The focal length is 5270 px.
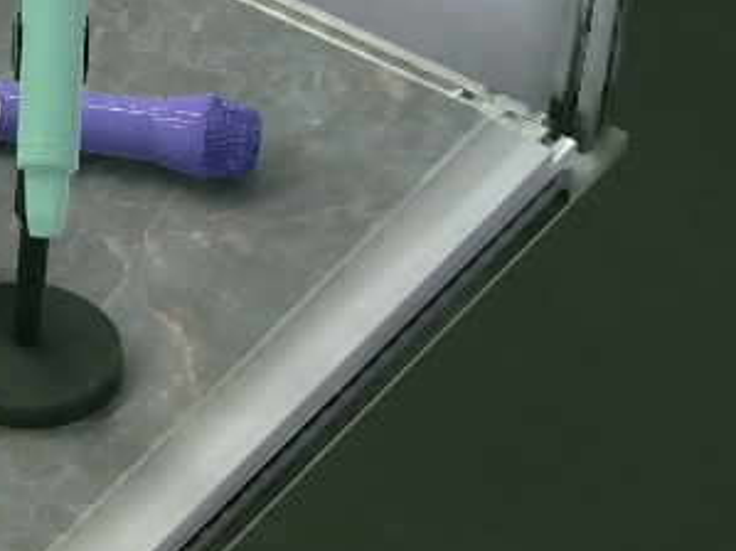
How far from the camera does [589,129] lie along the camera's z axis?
3.18 metres

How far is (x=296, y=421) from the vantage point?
2.93 meters

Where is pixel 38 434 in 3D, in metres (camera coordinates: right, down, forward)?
(-0.181, 0.087, 2.880)

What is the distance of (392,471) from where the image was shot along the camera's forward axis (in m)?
4.02

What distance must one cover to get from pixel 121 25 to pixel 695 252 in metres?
1.18

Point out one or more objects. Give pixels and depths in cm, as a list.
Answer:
- black stand (8,380): 288.4 cm
- mint green toy microphone (48,33): 273.5 cm
- purple toy microphone (119,124): 303.6 cm

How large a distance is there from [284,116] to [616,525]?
3.147 feet

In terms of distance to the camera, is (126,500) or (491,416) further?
(491,416)

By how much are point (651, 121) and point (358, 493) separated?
540 millimetres

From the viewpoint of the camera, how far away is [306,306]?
2990 millimetres

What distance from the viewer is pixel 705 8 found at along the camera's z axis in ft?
14.78

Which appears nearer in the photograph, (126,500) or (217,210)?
(126,500)

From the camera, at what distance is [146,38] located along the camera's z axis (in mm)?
3157

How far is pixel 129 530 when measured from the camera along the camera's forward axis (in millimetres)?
2834

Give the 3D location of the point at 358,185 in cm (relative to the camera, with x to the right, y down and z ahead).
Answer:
(-0.6, -5.2, 307.2)

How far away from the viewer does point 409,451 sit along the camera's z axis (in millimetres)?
4038

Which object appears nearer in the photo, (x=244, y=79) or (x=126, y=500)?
(x=126, y=500)

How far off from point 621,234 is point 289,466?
1331 millimetres
